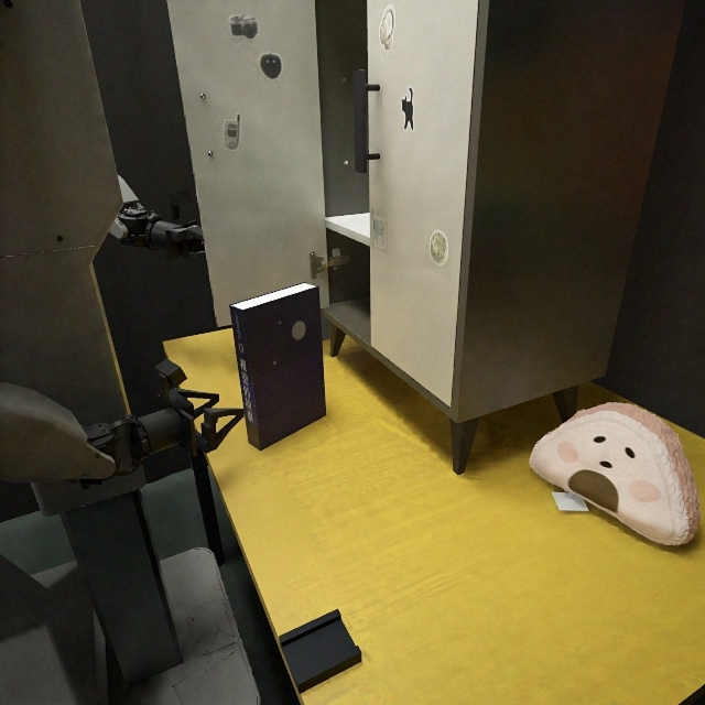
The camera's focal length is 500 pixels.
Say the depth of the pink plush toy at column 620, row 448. Its depth is about 700 millimeters.
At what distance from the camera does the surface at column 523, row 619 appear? About 587 millimeters from the camera.
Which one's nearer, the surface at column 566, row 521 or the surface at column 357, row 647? I'd say the surface at column 357, row 647.
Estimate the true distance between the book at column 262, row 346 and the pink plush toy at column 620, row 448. Estimated: 558 millimeters.
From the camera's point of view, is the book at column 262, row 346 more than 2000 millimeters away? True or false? False
